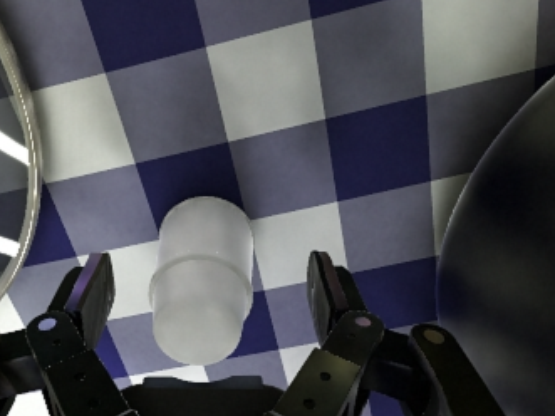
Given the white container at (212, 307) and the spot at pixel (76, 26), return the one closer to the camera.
white container at (212, 307)

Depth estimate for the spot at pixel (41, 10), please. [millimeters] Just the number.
163

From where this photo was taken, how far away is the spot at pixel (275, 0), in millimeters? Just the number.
173

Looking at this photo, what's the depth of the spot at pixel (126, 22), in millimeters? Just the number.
169

